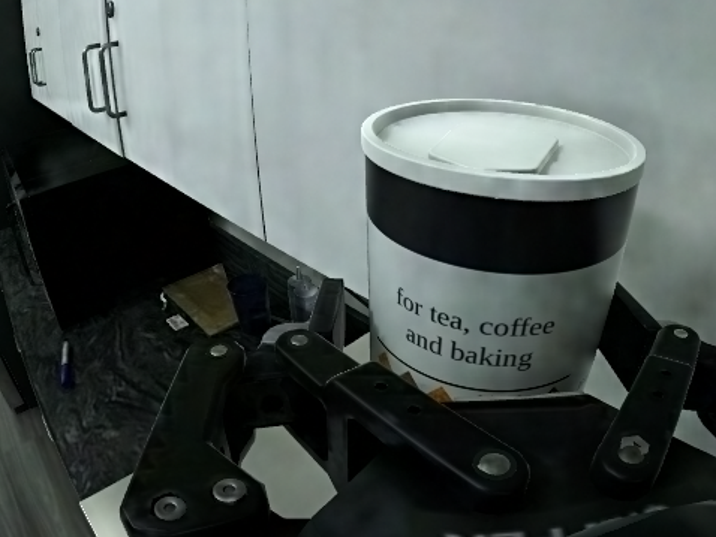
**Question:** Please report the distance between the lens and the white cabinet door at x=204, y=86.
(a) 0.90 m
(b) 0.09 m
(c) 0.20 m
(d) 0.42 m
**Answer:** d

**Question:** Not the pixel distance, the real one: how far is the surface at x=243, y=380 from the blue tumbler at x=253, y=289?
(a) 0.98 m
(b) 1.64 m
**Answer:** a

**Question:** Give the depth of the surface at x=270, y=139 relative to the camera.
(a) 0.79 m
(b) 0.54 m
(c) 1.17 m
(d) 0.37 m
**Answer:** d

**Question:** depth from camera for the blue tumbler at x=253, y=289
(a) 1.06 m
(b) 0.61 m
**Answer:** a

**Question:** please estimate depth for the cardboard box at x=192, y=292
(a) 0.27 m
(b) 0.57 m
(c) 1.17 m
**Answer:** c

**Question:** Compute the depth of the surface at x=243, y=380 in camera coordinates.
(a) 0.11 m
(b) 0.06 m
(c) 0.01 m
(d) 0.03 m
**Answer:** a

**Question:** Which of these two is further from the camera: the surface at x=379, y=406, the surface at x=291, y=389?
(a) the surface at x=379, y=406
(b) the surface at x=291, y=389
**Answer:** b

